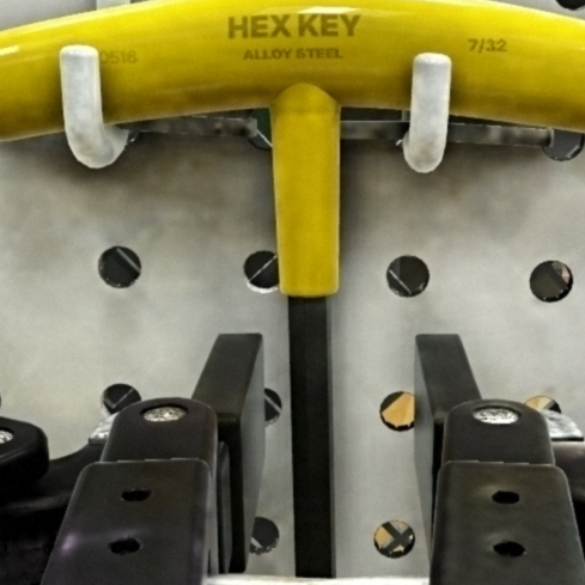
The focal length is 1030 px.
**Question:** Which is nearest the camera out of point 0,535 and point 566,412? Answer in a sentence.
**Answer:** Point 0,535 is the nearer one.

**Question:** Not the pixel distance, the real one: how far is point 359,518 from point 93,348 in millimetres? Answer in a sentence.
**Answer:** It's about 58 mm.

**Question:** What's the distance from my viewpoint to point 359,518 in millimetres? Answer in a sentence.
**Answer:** I'd estimate 193 mm.

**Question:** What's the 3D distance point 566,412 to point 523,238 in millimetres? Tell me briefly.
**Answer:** Roughly 33 mm.

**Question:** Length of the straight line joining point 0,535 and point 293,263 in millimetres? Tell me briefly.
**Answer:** approx 63 mm

